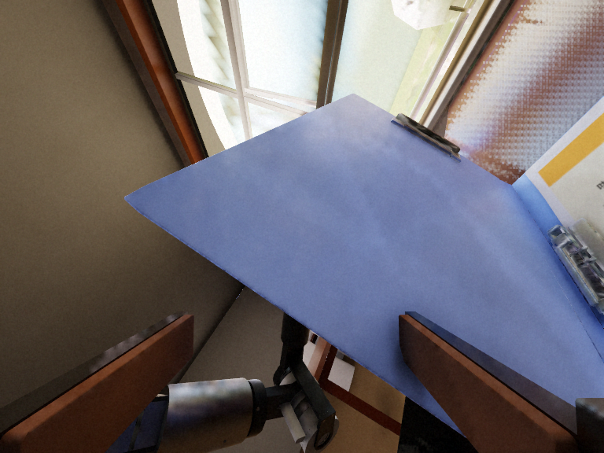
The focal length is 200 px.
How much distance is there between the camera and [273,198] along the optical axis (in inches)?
3.80

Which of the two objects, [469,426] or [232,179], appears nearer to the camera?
[469,426]

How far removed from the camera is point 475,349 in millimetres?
50

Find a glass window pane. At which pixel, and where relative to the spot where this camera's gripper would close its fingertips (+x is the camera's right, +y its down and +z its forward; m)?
(205, 38), offset (-0.643, -1.300, 1.290)

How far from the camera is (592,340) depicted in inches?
4.80

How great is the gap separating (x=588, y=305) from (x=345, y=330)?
0.675ft

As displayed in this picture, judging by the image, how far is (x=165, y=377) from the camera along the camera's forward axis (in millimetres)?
59

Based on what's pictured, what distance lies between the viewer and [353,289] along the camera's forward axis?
0.266ft

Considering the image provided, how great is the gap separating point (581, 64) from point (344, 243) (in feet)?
1.398

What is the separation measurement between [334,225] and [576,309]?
0.599 feet

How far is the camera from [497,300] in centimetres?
11.1

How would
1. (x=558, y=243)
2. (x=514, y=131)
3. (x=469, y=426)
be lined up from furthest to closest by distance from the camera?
(x=514, y=131), (x=558, y=243), (x=469, y=426)

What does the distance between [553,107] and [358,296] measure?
41.2 cm

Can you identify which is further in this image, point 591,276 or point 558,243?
point 558,243

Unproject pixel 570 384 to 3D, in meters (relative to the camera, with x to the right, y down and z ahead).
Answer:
(0.122, 0.072, 0.093)

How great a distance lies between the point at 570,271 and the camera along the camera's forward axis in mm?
157

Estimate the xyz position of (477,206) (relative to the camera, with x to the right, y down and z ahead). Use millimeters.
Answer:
(161, -18, 187)

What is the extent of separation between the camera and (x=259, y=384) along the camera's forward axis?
0.372 meters
